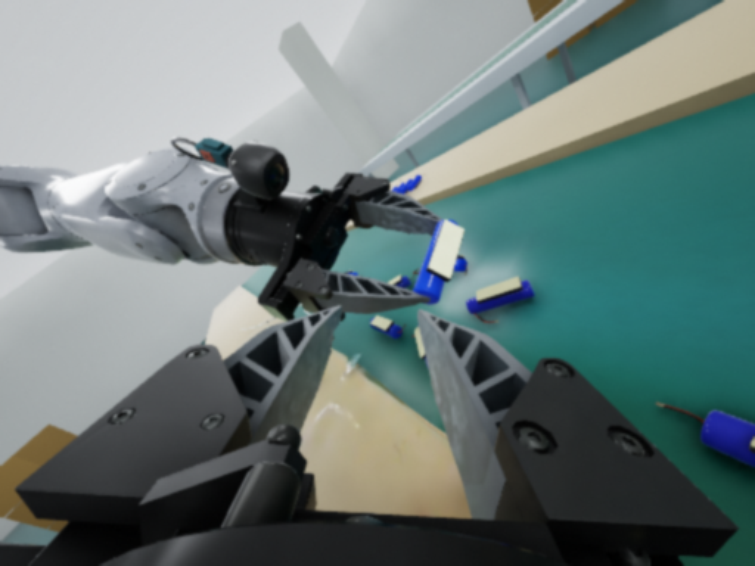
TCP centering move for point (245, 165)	81 millimeters to the left and 66 millimeters up
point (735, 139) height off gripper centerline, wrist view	94 millimeters up
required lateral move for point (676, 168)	right
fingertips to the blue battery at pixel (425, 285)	47 millimeters
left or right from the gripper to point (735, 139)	right
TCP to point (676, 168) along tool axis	176 millimeters
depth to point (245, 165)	151 millimeters
